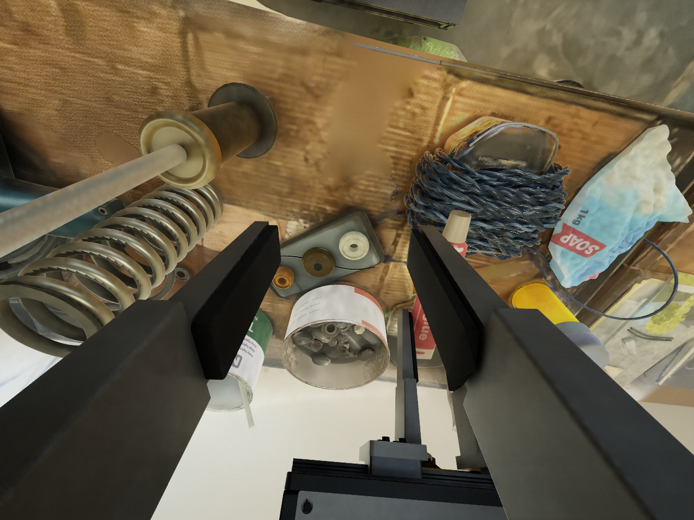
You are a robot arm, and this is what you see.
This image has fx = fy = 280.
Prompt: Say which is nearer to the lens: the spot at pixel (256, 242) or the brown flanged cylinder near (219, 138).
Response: spot at pixel (256, 242)

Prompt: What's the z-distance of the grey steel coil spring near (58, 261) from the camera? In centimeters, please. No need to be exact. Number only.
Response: 17

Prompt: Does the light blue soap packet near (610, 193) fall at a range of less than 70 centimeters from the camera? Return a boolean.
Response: True

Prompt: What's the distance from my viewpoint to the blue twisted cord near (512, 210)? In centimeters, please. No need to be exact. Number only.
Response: 24

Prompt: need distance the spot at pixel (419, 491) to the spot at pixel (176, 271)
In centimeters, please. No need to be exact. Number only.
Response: 39

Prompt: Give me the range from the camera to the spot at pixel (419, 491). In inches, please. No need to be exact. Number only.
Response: 5

